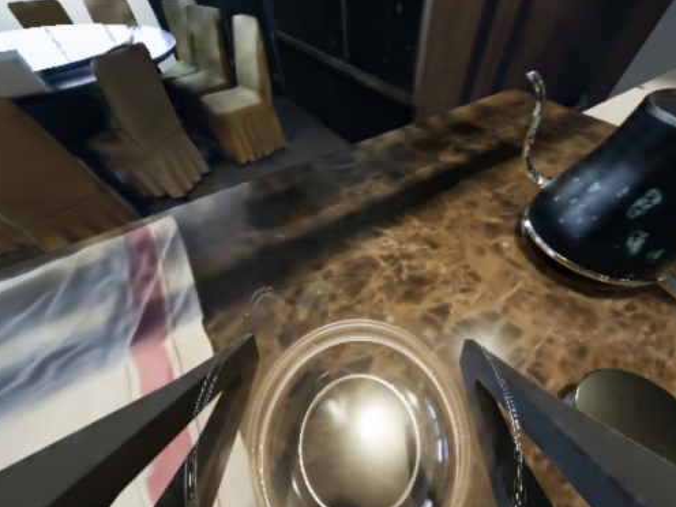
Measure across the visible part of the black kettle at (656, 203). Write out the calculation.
True span ≈ 18.3 cm
Endpoints: (648, 283), (670, 88)
Span in pixels = √((670 - 648)² + (283 - 88)²) = 196 px
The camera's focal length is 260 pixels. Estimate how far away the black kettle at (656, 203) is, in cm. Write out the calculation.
Distance = focal length · true span / span in pixels = 260 · 18.3 / 196 = 24.3 cm
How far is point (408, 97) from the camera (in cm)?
157.4
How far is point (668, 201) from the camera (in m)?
0.221
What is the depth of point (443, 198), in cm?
40.6
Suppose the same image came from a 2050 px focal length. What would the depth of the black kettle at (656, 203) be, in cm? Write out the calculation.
Distance = focal length · true span / span in pixels = 2050 · 18.3 / 196 = 191.4 cm
